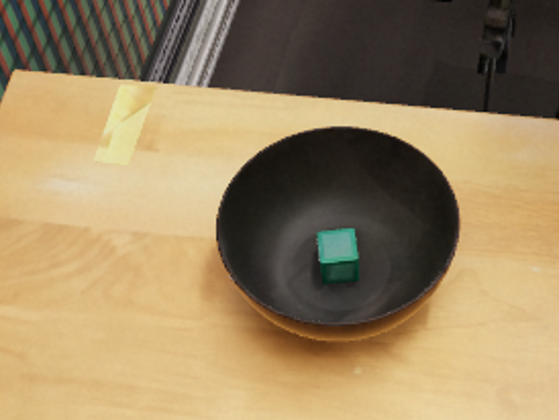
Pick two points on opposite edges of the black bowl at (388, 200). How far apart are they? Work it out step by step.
Real size ~ 17.2 cm
Opposite edges: (216, 233), (459, 233)
Apparent size = 459 - 216 = 243 px
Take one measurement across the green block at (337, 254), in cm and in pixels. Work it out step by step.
Real size ~ 3.9 cm
Opposite edges: (335, 230), (341, 283)
Apparent size = sqrt((341 - 335)**2 + (283 - 230)**2) = 53 px
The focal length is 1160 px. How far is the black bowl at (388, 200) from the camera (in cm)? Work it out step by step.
Depth = focal length * real size / apparent size = 1160 * 17.2 / 243 = 82.1 cm
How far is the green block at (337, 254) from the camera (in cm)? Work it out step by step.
Depth = focal length * real size / apparent size = 1160 * 3.9 / 53 = 85.4 cm
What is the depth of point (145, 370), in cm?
83.0
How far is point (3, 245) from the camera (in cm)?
89.4
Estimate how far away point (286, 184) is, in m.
0.874
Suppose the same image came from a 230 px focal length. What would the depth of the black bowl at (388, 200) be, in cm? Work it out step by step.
Depth = focal length * real size / apparent size = 230 * 17.2 / 243 = 16.3 cm
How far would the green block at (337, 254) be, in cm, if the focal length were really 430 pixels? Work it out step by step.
Depth = focal length * real size / apparent size = 430 * 3.9 / 53 = 31.6 cm
